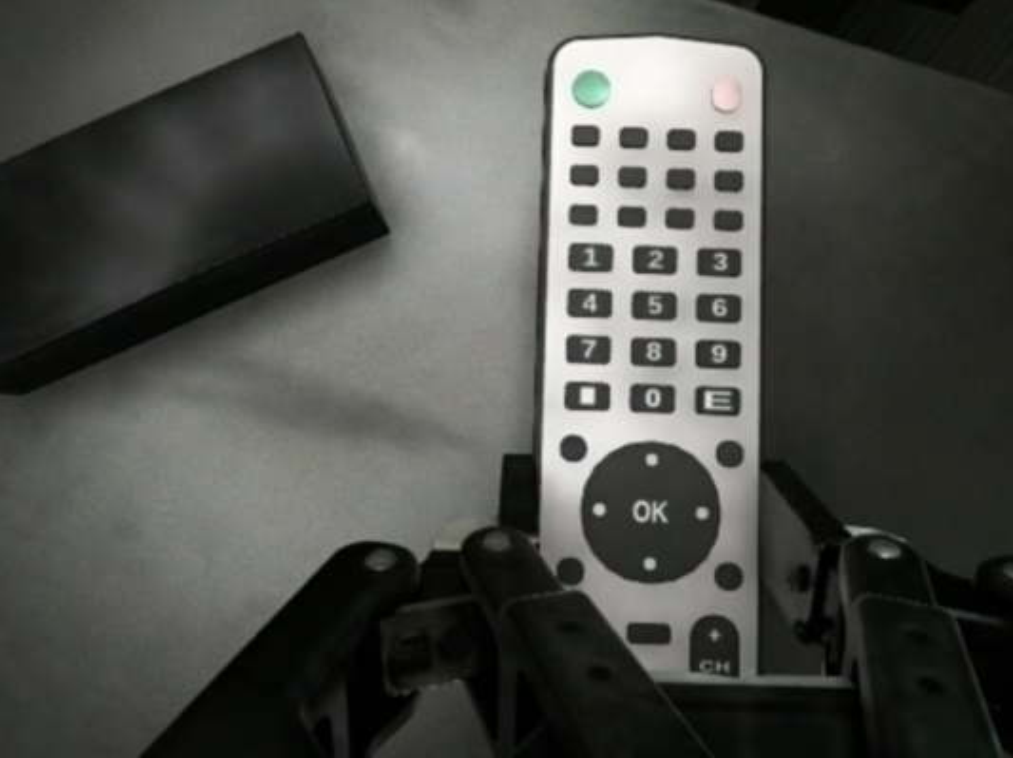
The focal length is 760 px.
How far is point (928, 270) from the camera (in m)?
0.232
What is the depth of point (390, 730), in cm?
11.5
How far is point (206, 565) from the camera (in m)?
0.229
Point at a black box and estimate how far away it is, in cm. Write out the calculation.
Position in the image: (27, 320)
Endpoints: (88, 121), (178, 326)
Size in pixels = √((178 − 88)² + (326 − 121)²) = 224 px
True size ≈ 6.1 cm
Distance from the camera = focal length × true size / size in pixels = 760 × 6.1 / 224 = 20.7 cm
